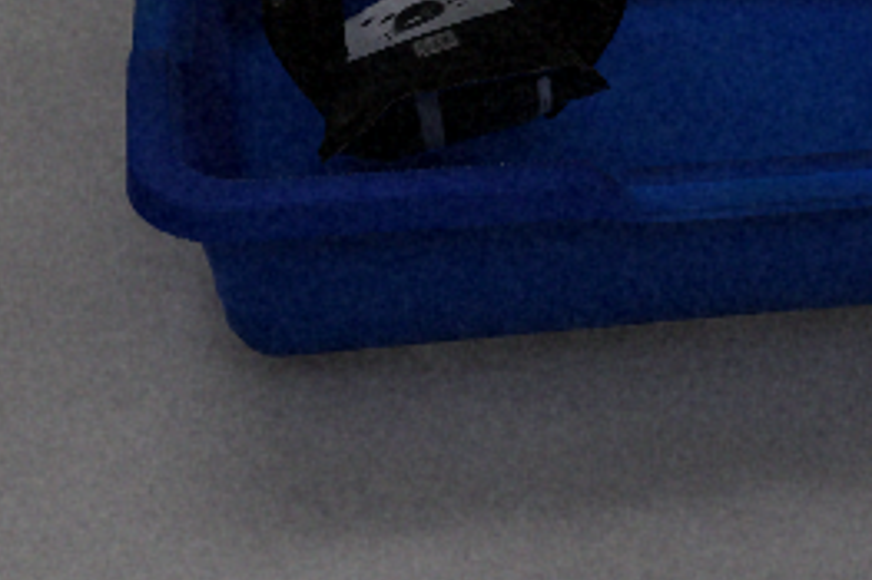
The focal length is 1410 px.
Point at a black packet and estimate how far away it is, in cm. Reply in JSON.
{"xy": [489, 74], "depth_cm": 40.2}
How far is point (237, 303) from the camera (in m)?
0.38
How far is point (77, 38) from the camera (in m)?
0.55
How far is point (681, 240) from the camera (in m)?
0.38
